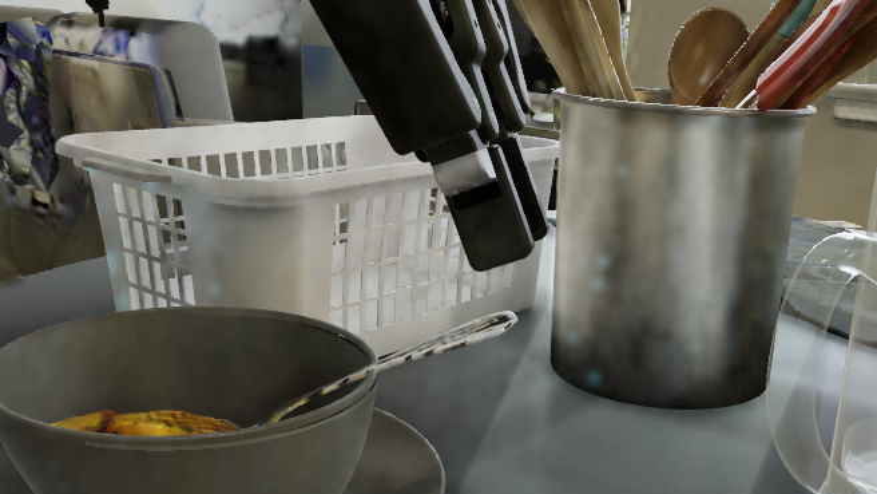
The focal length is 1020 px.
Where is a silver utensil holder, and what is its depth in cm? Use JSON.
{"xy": [622, 327], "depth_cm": 53.9}
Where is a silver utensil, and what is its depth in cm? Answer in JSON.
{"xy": [485, 332], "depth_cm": 35.6}
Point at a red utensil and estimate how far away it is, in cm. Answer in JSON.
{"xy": [801, 60], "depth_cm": 46.9}
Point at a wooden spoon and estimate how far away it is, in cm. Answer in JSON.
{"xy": [729, 72], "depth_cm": 56.9}
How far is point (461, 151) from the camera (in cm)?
31.6
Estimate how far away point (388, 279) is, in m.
0.77
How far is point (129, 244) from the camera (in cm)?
63.9
